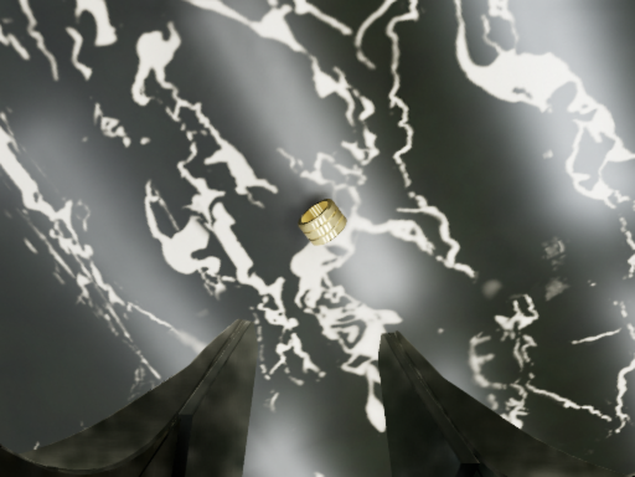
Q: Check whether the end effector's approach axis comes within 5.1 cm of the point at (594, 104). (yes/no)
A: no
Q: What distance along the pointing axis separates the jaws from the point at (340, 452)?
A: approx. 1.3 cm
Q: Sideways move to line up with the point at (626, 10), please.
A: right 8.3 cm
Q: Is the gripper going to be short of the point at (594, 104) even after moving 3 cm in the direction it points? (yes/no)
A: yes
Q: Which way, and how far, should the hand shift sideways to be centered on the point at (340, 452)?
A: right 0.9 cm
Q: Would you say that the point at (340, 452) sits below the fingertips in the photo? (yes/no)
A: yes
